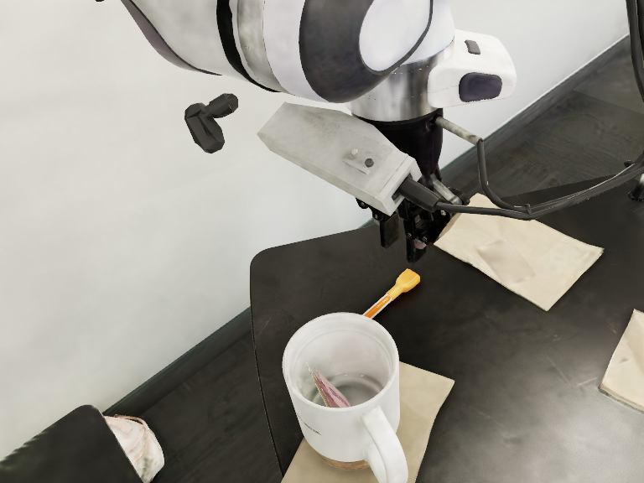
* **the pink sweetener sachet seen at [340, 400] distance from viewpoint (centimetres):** 46
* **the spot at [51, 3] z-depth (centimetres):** 98
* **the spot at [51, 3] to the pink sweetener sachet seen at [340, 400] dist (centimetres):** 90
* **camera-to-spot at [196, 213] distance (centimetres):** 143
